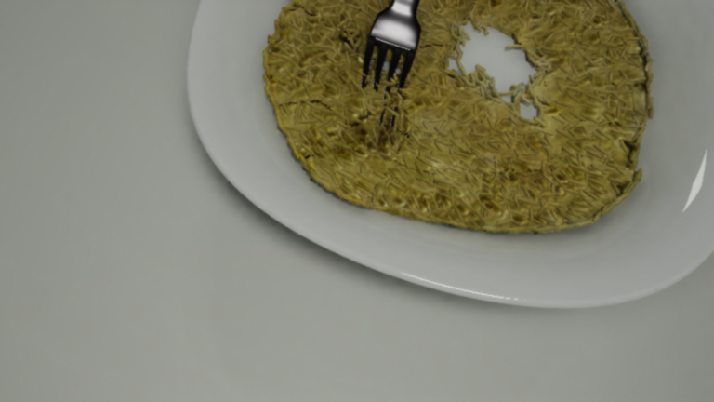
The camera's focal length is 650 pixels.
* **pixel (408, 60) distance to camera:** 10.6 in.
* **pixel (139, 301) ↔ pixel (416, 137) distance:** 4.7 in.
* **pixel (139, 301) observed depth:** 9.0 in.
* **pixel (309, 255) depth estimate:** 9.5 in.
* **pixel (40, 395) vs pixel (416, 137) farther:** Pixel (416, 137).
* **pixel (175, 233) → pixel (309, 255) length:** 2.0 in.
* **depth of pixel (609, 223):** 8.9 in.
